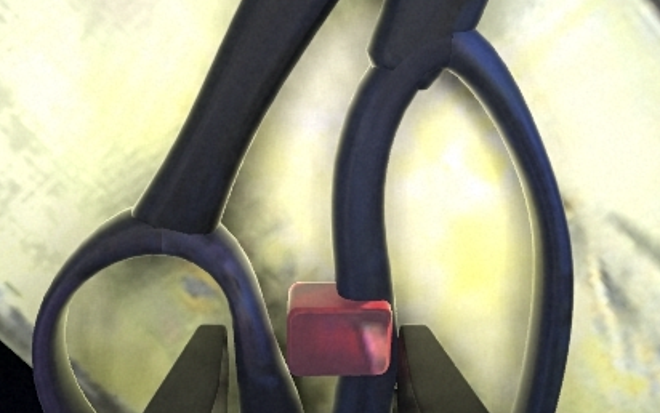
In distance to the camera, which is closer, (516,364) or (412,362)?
(412,362)

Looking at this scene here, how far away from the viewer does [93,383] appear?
14.6cm

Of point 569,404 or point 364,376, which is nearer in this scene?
point 364,376

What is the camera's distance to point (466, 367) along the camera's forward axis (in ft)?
0.48

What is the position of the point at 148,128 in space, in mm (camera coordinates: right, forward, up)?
(-29, 133, 12)

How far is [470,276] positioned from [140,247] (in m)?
0.06

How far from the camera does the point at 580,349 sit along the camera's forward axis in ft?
0.48

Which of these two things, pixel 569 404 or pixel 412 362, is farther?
pixel 569 404

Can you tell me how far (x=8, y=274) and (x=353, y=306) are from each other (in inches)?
2.32

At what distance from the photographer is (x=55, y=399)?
0.13m

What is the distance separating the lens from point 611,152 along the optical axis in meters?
0.14

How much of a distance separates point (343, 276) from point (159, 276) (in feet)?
0.11

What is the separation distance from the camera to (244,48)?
11.2cm

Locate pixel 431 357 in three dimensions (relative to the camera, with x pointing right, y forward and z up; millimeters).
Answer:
(14, 120, -21)

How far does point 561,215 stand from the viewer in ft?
0.40

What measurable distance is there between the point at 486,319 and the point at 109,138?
0.07 meters

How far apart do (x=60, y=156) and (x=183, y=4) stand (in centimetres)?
3.1

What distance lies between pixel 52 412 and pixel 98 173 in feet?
0.12

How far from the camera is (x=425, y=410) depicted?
0.11 meters

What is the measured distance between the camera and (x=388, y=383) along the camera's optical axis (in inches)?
5.07

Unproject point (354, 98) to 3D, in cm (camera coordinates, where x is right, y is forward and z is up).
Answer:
(0.3, 11.8, 1.5)
